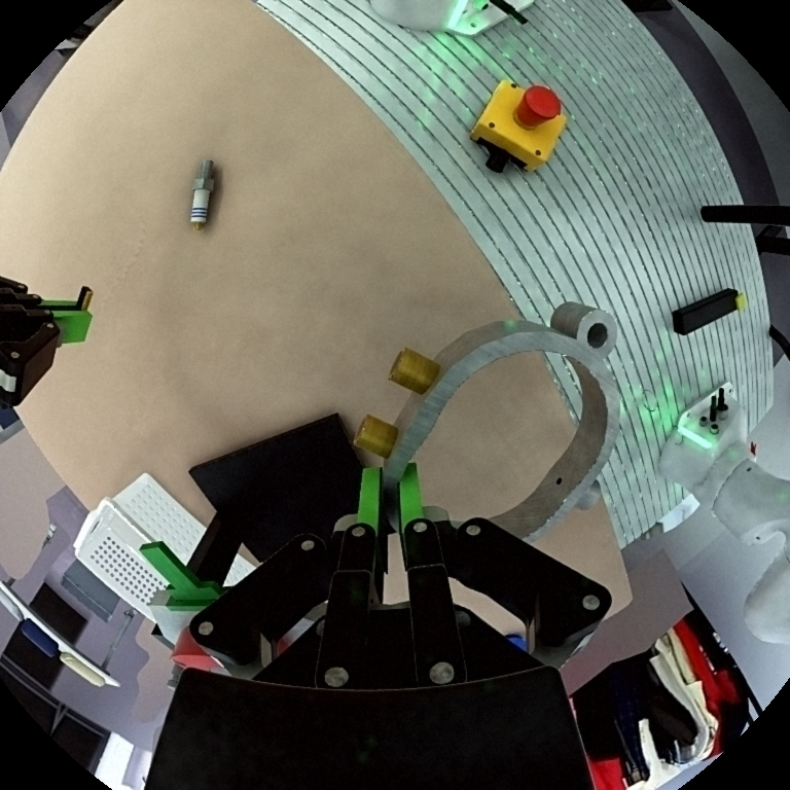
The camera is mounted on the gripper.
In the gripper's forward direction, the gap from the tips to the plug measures 4.3 inches.
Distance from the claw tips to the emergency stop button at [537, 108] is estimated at 12.8 inches.
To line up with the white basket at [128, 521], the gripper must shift left.
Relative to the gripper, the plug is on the left.
